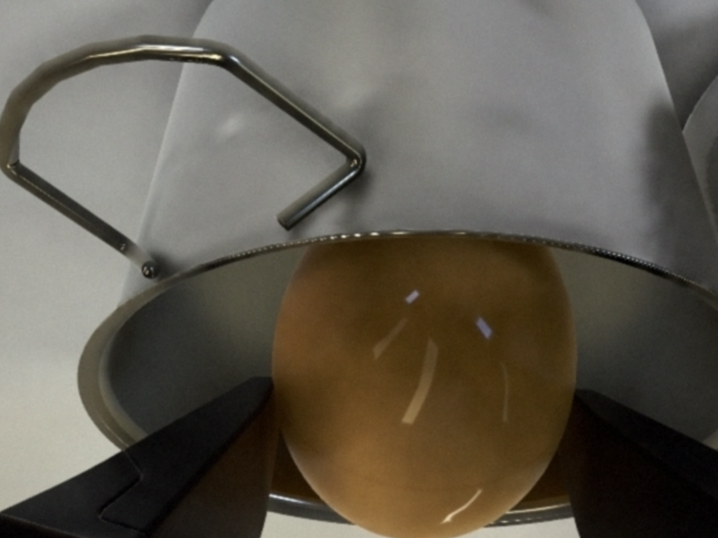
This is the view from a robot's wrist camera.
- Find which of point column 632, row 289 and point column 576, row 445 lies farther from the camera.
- Point column 632, row 289
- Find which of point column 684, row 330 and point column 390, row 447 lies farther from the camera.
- Point column 684, row 330
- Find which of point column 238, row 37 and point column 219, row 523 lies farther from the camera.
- Point column 238, row 37
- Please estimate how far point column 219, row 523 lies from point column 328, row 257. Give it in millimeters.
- 34 mm
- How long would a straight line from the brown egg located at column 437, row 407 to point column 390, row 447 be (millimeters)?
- 9 mm
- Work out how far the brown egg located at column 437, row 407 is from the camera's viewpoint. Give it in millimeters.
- 85 mm
